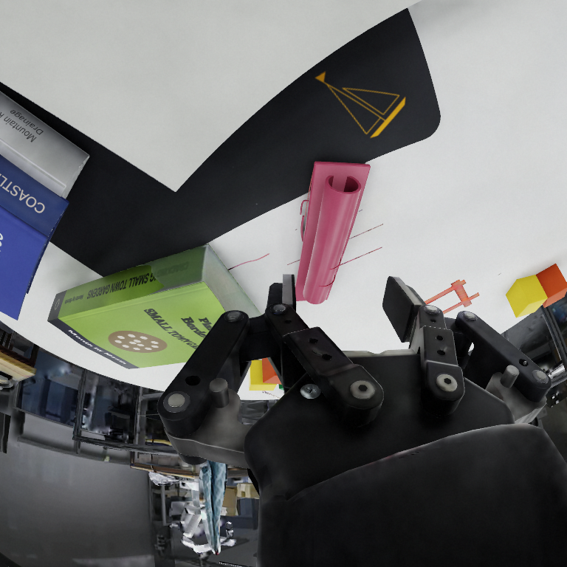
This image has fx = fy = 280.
Q: Is it more than 0.14 m from the camera to the red cube near 559,288?
A: Yes
Q: If I drew a straight line from point 252,3 to the yellow cube near 526,290, how long would it be in metres? No need to be exact.
A: 0.51
Q: What's the straight distance from the red cube near 559,288 over to point 215,309 in metres? No need to be exact.
A: 0.53
Q: What depth does the camera see the white book near 42,154 at in metres? No need to be exact.
A: 0.13
Q: How far away does the green book near 175,299 sit from the point where this was shot in metres? No need to be exact.
A: 0.25
